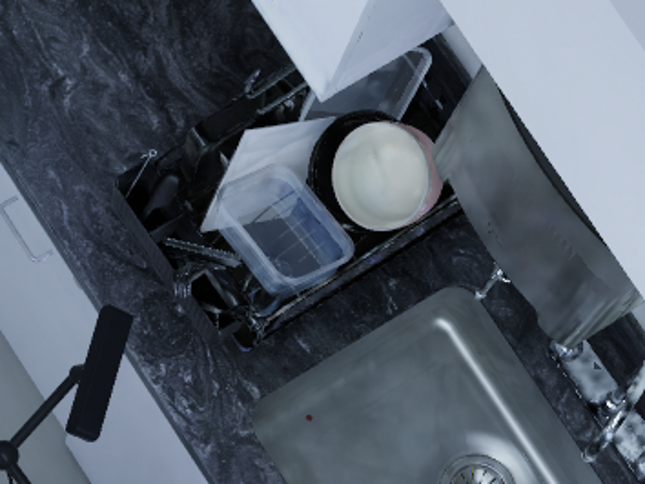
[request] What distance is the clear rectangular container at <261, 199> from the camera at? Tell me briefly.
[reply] Close to 14.9 feet.
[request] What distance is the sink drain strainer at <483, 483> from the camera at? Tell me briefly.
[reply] Close to 15.6 feet.
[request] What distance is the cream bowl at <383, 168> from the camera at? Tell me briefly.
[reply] Close to 15.0 feet.
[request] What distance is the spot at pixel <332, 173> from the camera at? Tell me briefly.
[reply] Close to 14.9 feet.
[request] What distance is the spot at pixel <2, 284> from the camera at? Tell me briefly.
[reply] Close to 16.9 feet.
